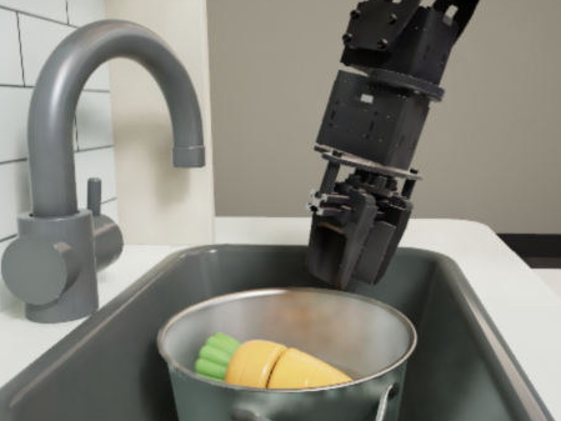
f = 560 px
the point at x=422, y=66 depth estimate:
271 mm
the faucet seen at x=80, y=53 observed depth:
258 mm
sensor-to-tap lever seen at x=91, y=204 distance:
292 mm
